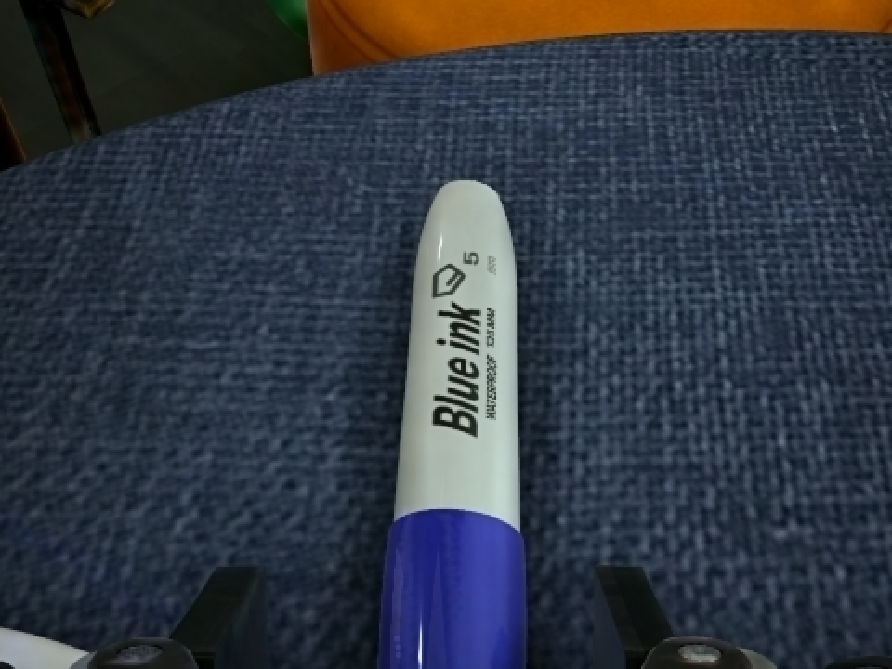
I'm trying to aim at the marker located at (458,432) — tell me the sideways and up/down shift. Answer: 0.4 cm to the right, 2.7 cm up
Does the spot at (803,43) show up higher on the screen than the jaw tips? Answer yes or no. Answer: yes
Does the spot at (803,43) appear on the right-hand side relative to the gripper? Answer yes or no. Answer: yes
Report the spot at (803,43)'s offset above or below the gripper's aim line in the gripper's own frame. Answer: 10.6 cm up
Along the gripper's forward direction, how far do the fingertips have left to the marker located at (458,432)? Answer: 1.9 cm
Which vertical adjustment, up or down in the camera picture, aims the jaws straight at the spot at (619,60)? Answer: up
